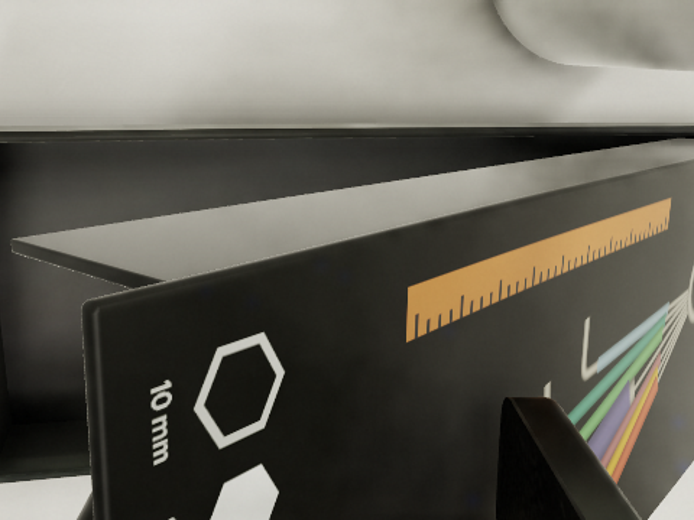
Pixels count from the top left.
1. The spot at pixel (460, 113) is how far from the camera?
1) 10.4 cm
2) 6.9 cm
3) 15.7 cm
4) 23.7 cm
4
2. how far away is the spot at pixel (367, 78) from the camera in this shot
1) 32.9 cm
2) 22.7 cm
2
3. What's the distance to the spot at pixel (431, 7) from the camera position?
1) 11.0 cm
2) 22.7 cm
2
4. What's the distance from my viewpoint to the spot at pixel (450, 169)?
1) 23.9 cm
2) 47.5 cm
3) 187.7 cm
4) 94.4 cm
1
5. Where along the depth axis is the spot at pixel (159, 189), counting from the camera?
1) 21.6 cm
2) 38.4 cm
1
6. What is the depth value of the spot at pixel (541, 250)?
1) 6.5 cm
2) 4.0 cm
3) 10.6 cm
3
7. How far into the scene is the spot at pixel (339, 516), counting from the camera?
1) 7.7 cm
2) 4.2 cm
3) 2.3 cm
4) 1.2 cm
1
